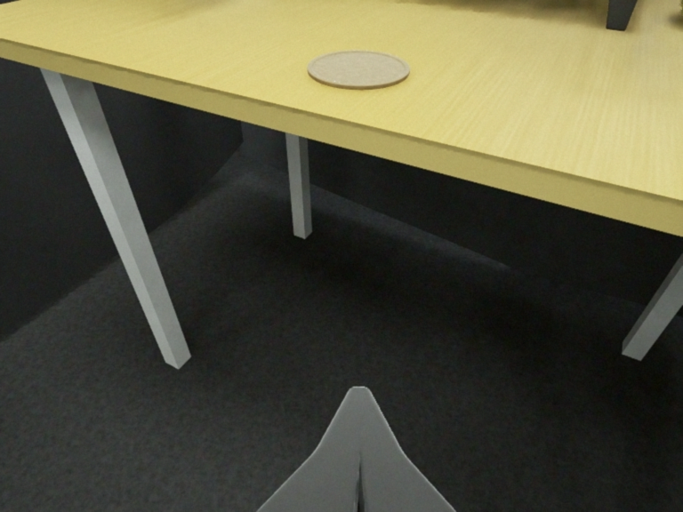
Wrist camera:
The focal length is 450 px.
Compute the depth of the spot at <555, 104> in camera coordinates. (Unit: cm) About 35.0 cm.
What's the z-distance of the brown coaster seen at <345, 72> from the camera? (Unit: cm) Its depth is about 39.1 cm.
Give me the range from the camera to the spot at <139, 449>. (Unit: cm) About 88.5 cm.
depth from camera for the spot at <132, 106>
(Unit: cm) Estimated at 118.4 cm.
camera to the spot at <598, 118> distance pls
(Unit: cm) It's about 33.1 cm away.
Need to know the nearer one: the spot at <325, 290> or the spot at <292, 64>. Pretty sure it's the spot at <292, 64>.
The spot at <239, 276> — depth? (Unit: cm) Close to 125.4 cm.
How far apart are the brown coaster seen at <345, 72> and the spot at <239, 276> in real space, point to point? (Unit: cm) Somewhere around 93.5 cm.
